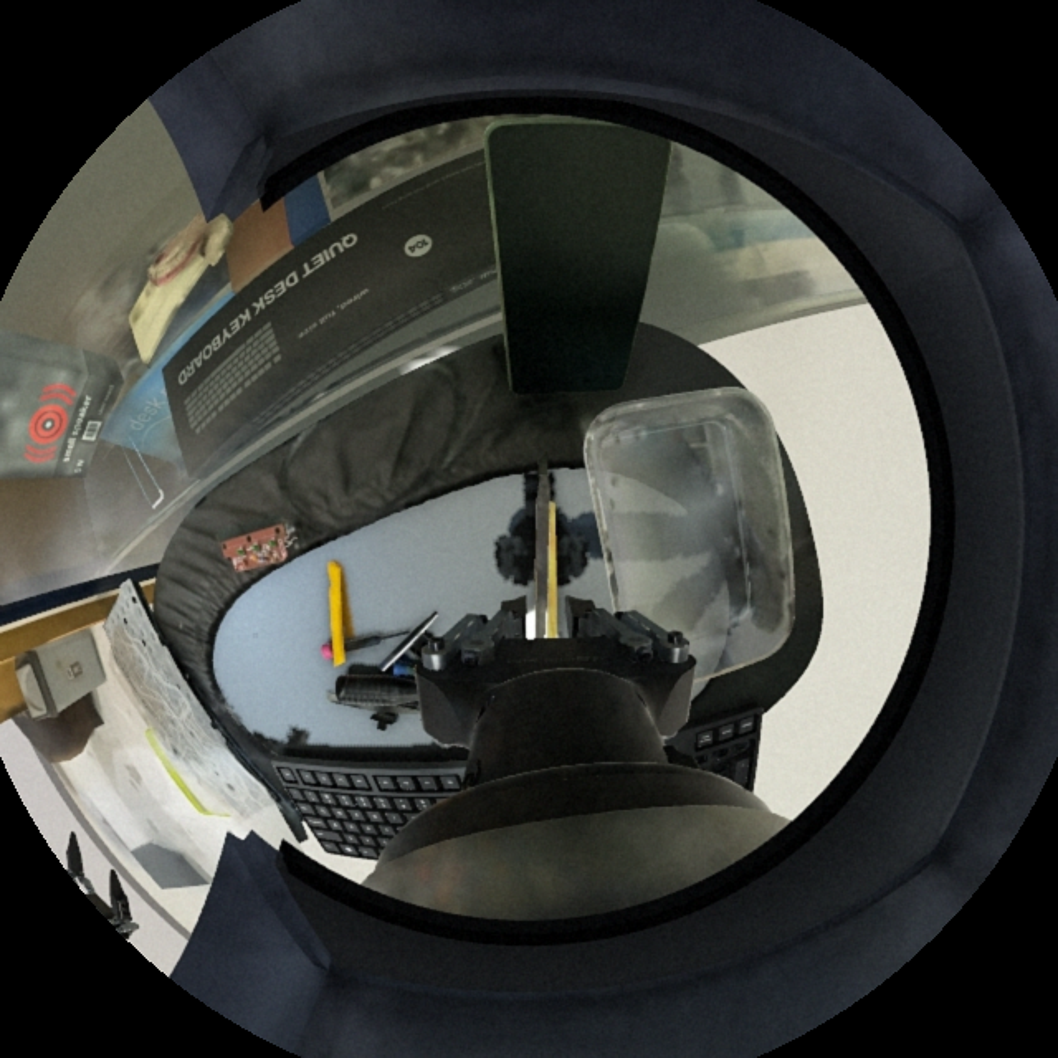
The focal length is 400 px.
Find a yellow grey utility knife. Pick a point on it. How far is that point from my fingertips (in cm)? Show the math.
Where the fingertips would meet: pixel (545, 599), depth ≈ 23.7 cm
Yellow grey utility knife: pixel (548, 534), depth ≈ 24.9 cm
Forward = object depth − fingertip depth = 24.9 − 23.7 = 1.2 cm
Right of the fingertips ≈ 0.2 cm
Down from the fingertips ≈ -3.9 cm
Straight-line distance = √(forward² + right² + down²) = √(1.2² + 0.2² + (-3.9)²) = 4.1 cm
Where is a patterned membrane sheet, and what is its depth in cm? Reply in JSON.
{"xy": [190, 749], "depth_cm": 26.5}
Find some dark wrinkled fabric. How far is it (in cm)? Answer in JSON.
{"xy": [372, 440], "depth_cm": 24.4}
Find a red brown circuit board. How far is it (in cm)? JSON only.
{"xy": [240, 548], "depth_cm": 24.9}
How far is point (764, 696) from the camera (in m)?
0.262
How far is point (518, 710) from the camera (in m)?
0.079
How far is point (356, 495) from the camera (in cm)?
24.7
